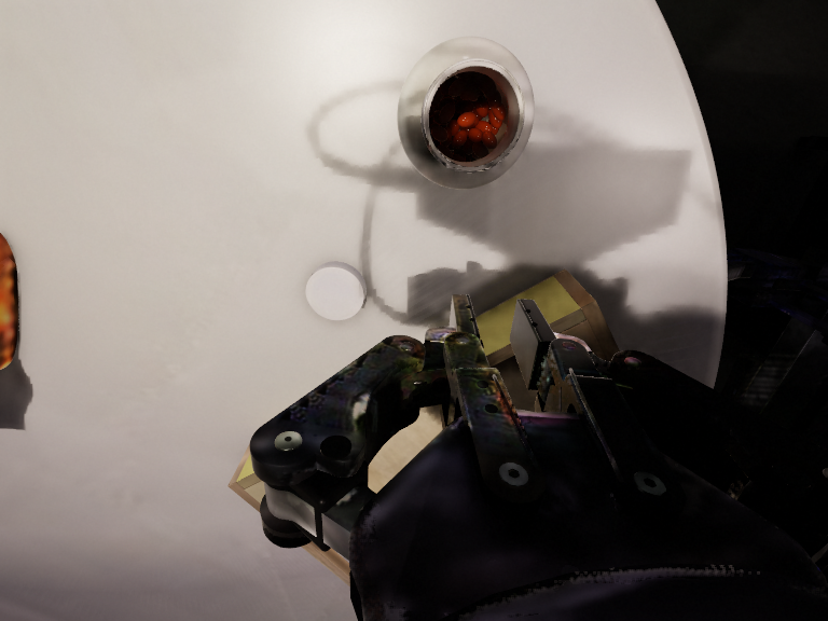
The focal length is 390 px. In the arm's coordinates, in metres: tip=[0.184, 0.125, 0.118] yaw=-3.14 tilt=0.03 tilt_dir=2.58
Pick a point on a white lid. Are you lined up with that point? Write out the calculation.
White lid: pixel (331, 290)
Where the gripper would land: (465, 250)
Gap right in the image ≈ -0.087 m
Gap up in the image ≈ -0.030 m
Image right, in the arm's axes = (cos(yaw), sin(yaw)) = (cos(-3.14), sin(-3.14)) = (-1.000, -0.002)
Image up, in the arm's axes = (-sin(yaw), cos(yaw)) = (0.002, -1.000)
Move = gap right * image right + gap up * image up = -0.087 * (-1.000, -0.002) + (-0.030) * (0.002, -1.000) = (0.087, 0.030) m
Goal = tip + move = (0.184, 0.125) + (0.087, 0.030) = (0.271, 0.155) m
Length of the move = sqrt(0.087^2 + 0.030^2) = 0.092 m
Lined up (within 0.02 m)? 0.092 >= 0.02, so no
